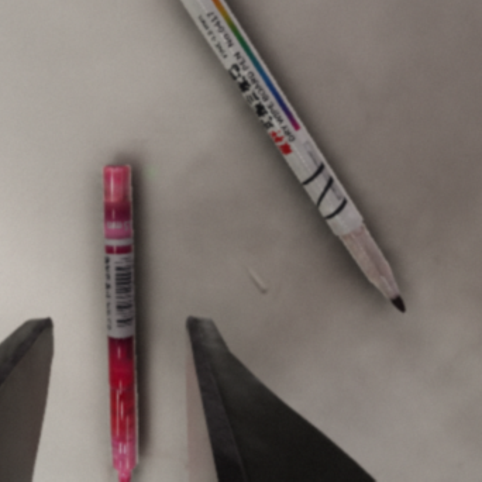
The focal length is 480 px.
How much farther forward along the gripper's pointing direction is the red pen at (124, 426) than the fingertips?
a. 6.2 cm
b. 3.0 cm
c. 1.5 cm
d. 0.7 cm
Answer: b.
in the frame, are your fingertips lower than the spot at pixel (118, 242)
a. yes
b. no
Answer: a.
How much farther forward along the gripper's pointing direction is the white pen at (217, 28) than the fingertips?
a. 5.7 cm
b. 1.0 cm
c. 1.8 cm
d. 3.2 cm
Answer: d.
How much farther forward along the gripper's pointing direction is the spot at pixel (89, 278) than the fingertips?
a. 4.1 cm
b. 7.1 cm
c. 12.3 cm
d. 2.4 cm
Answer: a.
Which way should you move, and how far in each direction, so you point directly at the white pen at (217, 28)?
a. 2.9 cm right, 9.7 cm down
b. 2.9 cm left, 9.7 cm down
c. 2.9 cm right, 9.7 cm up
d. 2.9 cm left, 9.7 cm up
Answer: c.
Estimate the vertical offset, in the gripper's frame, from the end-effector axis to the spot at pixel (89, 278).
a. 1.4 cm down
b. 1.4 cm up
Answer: b.
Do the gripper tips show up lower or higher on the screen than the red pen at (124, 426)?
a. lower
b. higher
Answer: b.
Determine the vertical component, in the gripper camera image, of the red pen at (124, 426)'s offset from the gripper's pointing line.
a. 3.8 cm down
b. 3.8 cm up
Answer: a.
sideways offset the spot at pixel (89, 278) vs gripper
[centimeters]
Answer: 1.5 cm left.
